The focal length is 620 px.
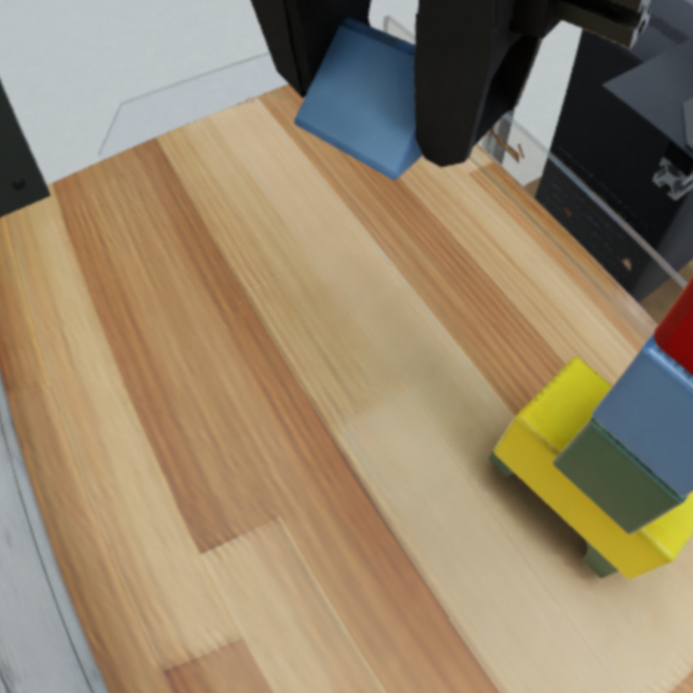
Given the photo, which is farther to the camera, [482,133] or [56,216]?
[56,216]

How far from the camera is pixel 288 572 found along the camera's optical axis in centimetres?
19.7

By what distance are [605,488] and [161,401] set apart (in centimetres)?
15.6

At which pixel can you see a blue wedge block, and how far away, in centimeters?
[372,87], 12.1 centimeters

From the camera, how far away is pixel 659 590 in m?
0.19

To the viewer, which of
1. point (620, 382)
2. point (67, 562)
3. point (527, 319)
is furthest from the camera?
point (527, 319)

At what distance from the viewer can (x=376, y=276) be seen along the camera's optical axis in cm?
25.5

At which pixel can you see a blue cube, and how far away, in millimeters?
(686, 451), 110 millimeters

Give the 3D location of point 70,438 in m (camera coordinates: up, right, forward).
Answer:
(-0.038, -0.101, 0.216)

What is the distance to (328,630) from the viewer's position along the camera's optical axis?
18.8cm

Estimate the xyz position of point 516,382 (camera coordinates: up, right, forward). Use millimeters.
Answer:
(-15, 64, 231)

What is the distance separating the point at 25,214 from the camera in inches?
10.62

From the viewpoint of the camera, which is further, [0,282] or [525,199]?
[525,199]

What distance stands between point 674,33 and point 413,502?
503mm

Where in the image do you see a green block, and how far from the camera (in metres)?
(627,488), 0.134 metres

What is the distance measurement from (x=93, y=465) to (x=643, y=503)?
177 mm

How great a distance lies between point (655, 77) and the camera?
307 mm

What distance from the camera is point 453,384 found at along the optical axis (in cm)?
23.1

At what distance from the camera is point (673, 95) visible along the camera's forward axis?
299mm

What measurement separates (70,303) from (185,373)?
0.06 m
